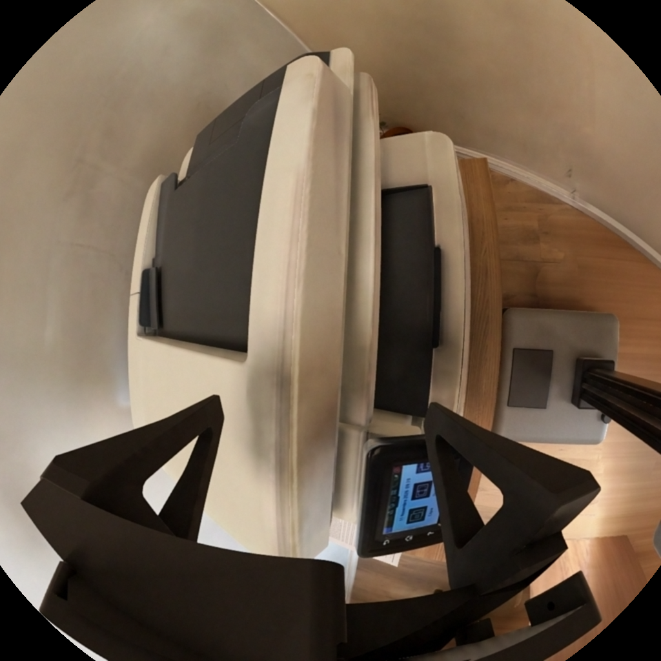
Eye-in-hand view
The distance from the camera to the point at (454,496) is 8.6 centimeters.
The Euclidean distance from the point at (319,173) to the point at (454,496) measures 15.7 centimeters.
The camera is separated from the point at (157,203) by 27.6 centimeters.
The camera is separated from the point at (205,456) by 9.4 centimeters.
From the camera's viewpoint, the closer of the point at (494,371) and the point at (240,228) is the point at (240,228).
Relative to the camera, the point at (428,532) sits at a depth of 15.0 centimeters.
The point at (319,173) lies at roughly 12.7 centimeters from the camera.
